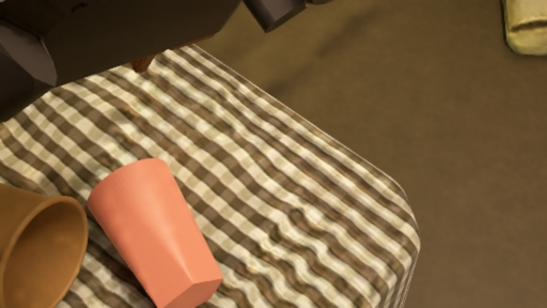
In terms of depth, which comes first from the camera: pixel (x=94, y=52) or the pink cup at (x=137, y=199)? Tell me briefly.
Pixel (x=94, y=52) is in front.

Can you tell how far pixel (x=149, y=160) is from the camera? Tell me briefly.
It's about 59.9 cm away.

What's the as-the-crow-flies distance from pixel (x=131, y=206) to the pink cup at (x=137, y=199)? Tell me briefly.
0.6 cm or so.

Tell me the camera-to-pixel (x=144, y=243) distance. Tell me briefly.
Its depth is about 57.2 cm.

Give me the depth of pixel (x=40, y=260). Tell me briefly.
Approximately 61.7 cm.

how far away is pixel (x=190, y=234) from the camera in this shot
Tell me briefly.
Somewhere near 58.4 cm.

